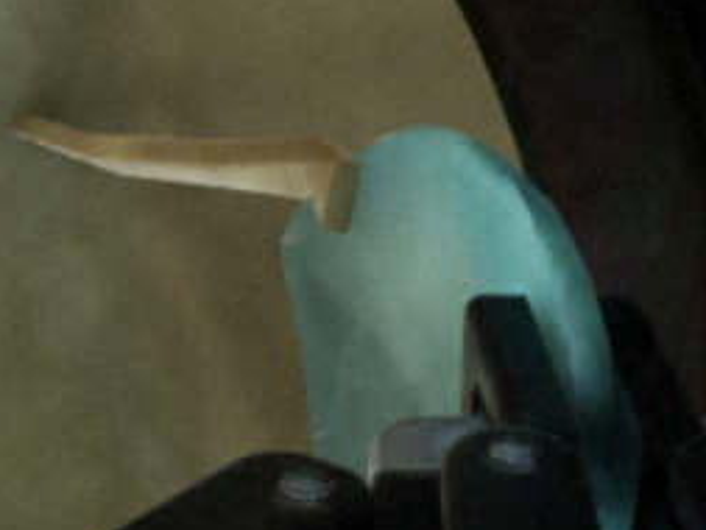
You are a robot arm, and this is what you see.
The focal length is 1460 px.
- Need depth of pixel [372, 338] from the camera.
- approx. 22.8 centimetres
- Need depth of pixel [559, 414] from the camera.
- approx. 13.6 centimetres
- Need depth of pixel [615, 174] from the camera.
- approx. 23.2 centimetres
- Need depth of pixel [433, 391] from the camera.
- approx. 20.6 centimetres
